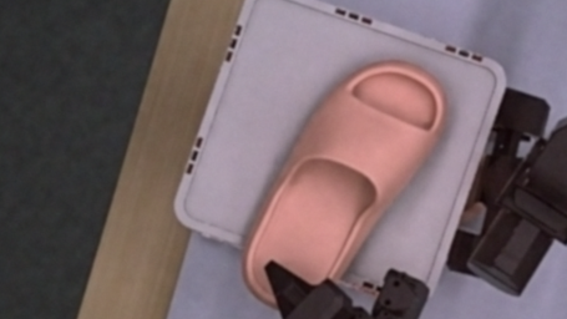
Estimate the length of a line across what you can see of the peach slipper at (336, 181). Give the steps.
True span ≈ 25.9 cm
Edges: (254, 296), (419, 67)
Span in the image = √((419 - 254)² + (296 - 67)²) = 282 px
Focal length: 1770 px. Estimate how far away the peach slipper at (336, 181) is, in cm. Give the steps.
Distance = focal length · true span / span in the image = 1770 · 25.9 / 282 = 162.6 cm
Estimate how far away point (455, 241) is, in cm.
172.3
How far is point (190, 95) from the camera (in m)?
1.864
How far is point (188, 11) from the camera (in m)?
1.870
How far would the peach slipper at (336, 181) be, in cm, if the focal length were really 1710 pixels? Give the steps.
Distance = focal length · true span / span in the image = 1710 · 25.9 / 282 = 157.1 cm
